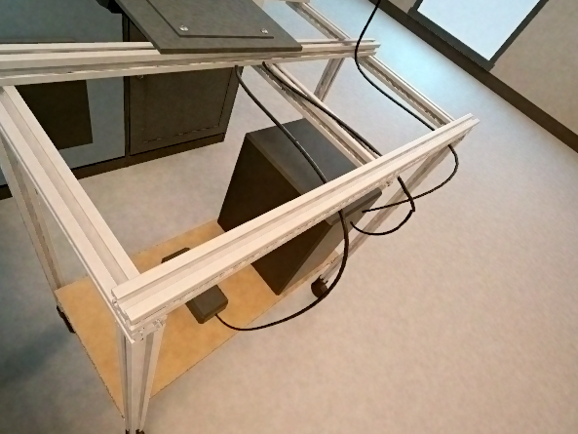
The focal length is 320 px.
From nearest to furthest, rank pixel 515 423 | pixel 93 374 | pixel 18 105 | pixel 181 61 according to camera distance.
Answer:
pixel 18 105, pixel 181 61, pixel 93 374, pixel 515 423

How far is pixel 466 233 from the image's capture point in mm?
1378

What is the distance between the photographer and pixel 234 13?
38.5 centimetres

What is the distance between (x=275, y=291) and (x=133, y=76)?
1.942 feet

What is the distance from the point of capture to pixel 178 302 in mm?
175

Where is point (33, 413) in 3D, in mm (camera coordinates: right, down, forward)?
(-446, 342, 556)

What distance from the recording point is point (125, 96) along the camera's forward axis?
773mm

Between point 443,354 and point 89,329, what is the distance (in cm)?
91.6

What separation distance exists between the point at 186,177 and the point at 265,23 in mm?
680

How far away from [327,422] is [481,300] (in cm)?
76.1

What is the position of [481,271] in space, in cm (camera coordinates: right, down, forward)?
(75.2, 21.3, 125.6)

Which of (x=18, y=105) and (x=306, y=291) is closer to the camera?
(x=18, y=105)

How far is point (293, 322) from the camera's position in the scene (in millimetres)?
838

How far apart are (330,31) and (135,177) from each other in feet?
2.197

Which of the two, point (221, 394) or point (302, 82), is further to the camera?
point (302, 82)

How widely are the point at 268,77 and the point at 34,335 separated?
660mm

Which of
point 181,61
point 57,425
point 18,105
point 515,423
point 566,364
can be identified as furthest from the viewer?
point 566,364

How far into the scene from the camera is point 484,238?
1.406 metres

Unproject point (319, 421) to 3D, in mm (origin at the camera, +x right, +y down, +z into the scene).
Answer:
(67, 456, 713)

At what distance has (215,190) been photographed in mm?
1018

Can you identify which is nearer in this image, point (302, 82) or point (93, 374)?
point (93, 374)

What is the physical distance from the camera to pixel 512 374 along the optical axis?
0.996 meters

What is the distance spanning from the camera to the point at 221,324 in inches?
23.38
